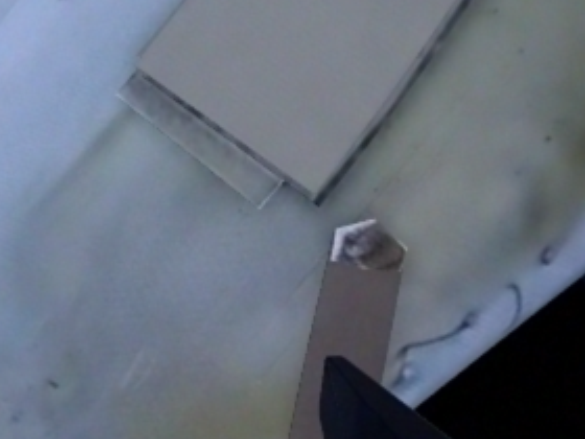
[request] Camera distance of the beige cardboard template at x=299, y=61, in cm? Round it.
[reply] 21 centimeters, roughly.
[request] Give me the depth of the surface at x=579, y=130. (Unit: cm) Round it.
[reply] I'd say 23 centimeters.
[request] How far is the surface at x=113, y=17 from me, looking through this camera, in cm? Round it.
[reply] Close to 20 centimeters.
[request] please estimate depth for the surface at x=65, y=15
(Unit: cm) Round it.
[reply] The camera is 20 centimeters from the surface at x=65, y=15.
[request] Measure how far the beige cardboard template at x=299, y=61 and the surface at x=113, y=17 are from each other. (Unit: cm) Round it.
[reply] Straight line: 7 centimeters.
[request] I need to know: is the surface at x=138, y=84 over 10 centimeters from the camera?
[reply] yes
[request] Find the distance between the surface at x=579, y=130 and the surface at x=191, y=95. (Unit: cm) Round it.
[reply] I get 14 centimeters.
